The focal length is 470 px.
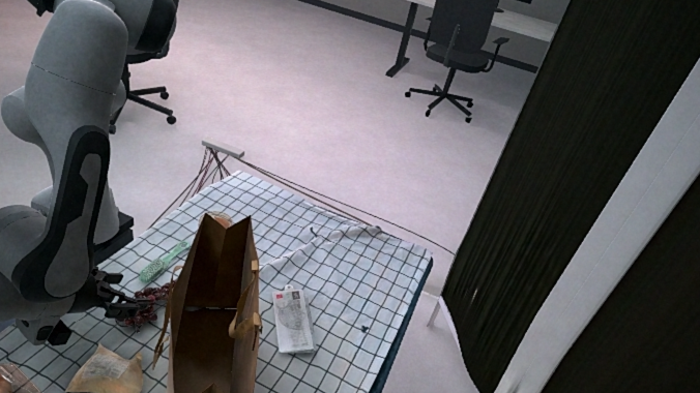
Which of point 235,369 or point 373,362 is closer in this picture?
point 235,369

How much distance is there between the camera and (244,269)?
0.961m

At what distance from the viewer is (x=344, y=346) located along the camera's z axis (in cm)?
104.0

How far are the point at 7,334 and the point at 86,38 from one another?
2.074 ft

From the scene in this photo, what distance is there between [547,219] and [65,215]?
3.605 ft

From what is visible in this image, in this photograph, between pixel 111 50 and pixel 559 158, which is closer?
pixel 111 50

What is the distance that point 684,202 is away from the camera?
20.56 inches

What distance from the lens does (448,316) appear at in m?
1.865

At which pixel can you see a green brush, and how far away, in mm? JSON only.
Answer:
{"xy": [157, 269], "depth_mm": 1096}

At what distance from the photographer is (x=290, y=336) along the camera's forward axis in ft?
3.359

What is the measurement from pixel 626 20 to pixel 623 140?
27.0 cm

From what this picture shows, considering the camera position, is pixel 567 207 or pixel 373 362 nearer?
pixel 373 362

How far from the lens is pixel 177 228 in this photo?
1242 mm

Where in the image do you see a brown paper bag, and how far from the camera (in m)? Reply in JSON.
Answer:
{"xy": [216, 250], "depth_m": 0.928}

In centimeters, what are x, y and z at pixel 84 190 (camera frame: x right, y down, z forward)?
(-36.6, -0.8, 64.9)

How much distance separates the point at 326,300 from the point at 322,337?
11.3 centimetres

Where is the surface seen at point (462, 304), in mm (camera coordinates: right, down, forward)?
(419, 404, 1758)

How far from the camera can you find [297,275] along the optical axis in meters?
1.192

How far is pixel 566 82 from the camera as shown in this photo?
49.93 inches
